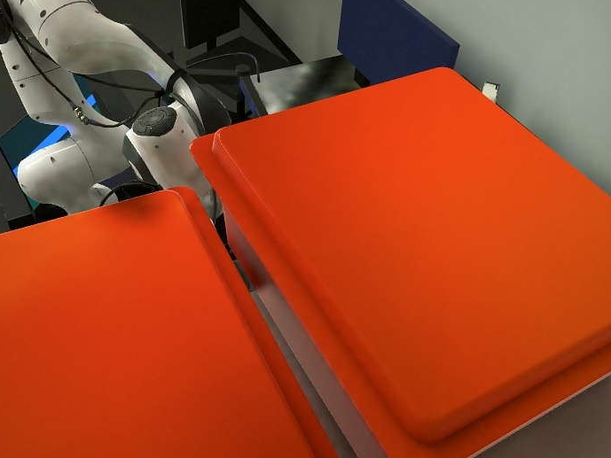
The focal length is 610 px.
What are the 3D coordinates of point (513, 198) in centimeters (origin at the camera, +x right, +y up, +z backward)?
(21.4, 3.1, -62.0)

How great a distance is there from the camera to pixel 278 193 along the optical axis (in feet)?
1.982

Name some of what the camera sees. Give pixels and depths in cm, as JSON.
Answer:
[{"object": "orange case", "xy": [497, 291], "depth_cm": 53.6}]

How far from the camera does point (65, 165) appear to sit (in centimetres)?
121.8

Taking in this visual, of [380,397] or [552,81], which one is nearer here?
[380,397]

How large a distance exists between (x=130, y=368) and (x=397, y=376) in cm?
21.7

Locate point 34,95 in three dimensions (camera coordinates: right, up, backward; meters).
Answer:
(-0.524, 0.259, -1.173)

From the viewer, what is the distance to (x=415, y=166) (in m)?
0.646

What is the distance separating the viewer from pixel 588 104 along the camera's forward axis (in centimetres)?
224.2

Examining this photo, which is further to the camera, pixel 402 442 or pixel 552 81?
pixel 552 81

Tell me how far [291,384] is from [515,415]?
18.6 cm

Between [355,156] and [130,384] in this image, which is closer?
[130,384]

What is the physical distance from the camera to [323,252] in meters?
0.554

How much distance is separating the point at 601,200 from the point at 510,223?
11.3 centimetres

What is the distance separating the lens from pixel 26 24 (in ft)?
3.408

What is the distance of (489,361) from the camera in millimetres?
485

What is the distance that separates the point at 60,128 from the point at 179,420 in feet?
4.397

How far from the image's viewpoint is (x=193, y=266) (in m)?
0.576
